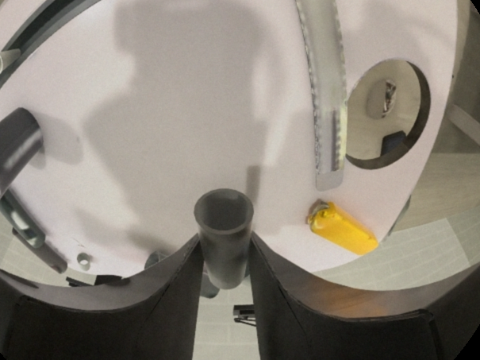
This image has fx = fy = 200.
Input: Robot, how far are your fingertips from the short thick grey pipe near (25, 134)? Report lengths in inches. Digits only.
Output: 6.0
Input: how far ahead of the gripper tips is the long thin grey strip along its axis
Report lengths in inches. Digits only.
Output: 1.1
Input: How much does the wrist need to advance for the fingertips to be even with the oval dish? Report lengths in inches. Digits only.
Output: 11.0
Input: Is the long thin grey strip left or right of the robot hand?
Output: right
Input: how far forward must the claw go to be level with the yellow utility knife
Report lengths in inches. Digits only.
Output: 0.8
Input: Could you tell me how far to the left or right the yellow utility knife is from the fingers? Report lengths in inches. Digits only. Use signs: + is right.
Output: 3.6
